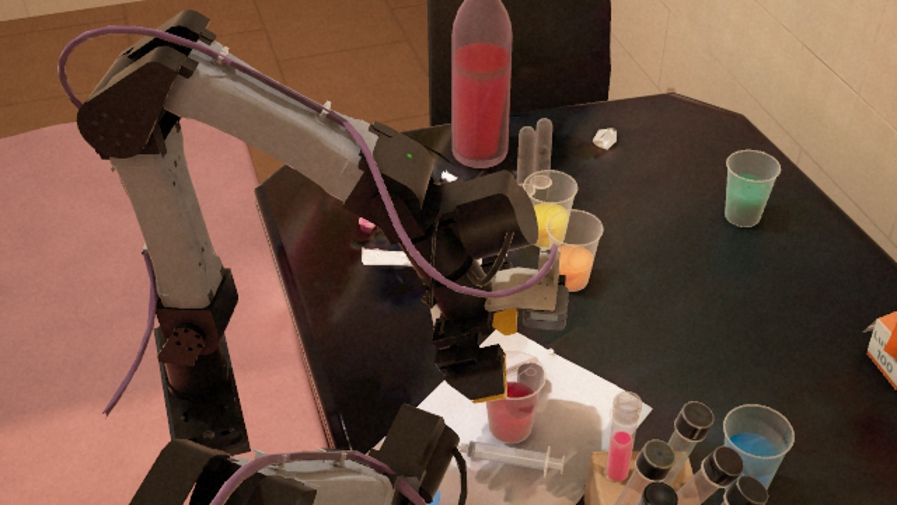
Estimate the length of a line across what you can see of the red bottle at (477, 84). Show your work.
Physical size: about 8.0 cm
Edges: (451, 84), (509, 84)
Size in pixels = 509 - 451 = 58 px
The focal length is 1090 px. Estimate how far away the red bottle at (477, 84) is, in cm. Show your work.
Distance from the camera = focal length * physical size / size in pixels = 1090 * 8.0 / 58 = 150.3 cm
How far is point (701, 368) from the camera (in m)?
1.28
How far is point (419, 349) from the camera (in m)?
1.30
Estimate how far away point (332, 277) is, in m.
1.40
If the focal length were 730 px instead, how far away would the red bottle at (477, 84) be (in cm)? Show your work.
Distance from the camera = focal length * physical size / size in pixels = 730 * 8.0 / 58 = 100.7 cm
